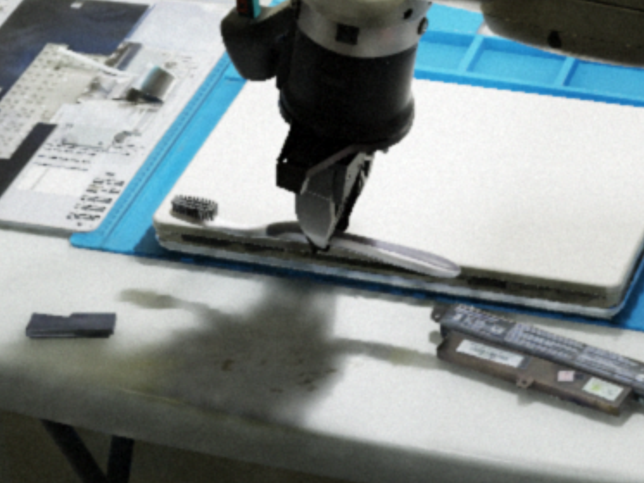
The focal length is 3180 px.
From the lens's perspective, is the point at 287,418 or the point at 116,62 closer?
the point at 287,418

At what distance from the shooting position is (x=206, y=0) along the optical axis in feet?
7.51

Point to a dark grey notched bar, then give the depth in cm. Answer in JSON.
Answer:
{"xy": [44, 321], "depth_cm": 197.0}

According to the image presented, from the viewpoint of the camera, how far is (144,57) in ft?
7.30

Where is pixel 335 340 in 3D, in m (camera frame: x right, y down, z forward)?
(0.008, 0.061, 1.943)

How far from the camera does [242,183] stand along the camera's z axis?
2038 millimetres

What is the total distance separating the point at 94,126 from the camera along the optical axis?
2152 millimetres

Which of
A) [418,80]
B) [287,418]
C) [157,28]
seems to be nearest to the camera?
[287,418]

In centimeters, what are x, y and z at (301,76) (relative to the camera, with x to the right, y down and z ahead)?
(-1.2, -9.5, 183.1)

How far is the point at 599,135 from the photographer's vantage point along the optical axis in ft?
6.75

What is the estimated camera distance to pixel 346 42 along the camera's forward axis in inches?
70.53

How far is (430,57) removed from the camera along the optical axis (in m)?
2.21

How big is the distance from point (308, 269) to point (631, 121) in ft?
0.79

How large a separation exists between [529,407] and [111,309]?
28.2cm

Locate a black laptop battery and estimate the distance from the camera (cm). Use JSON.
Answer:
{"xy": [605, 380], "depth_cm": 186.9}

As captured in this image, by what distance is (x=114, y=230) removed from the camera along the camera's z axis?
6.733 feet

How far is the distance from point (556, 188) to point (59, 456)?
77.5 cm

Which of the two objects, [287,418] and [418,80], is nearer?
[287,418]

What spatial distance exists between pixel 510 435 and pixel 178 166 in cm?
36.9
